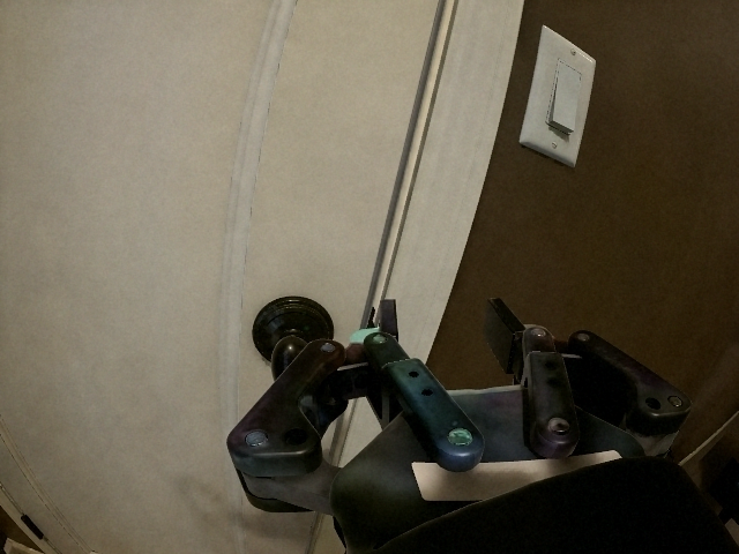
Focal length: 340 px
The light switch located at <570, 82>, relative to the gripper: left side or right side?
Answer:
Right
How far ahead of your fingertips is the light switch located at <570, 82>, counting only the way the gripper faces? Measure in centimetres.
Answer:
13.2cm
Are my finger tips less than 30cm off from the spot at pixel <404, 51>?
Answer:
Yes
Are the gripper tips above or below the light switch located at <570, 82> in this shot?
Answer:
Below
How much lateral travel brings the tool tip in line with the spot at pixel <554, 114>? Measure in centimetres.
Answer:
12.3cm to the right
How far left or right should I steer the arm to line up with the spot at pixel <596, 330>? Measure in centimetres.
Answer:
26.3cm to the right
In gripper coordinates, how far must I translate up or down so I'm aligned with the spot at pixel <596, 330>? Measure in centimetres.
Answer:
12.0cm down
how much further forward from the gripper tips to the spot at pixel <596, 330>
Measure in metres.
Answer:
0.191m
